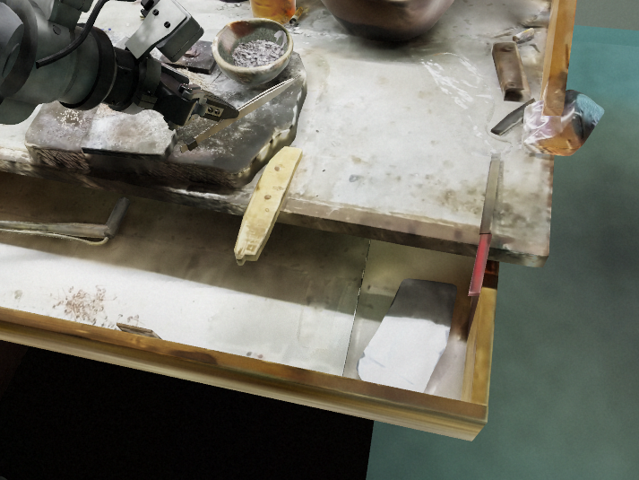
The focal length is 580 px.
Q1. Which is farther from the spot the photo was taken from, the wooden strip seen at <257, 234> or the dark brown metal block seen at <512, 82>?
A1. The dark brown metal block.

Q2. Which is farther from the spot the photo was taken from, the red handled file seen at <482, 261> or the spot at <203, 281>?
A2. The spot at <203, 281>.

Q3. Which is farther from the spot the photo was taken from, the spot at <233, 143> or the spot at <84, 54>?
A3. The spot at <233, 143>.

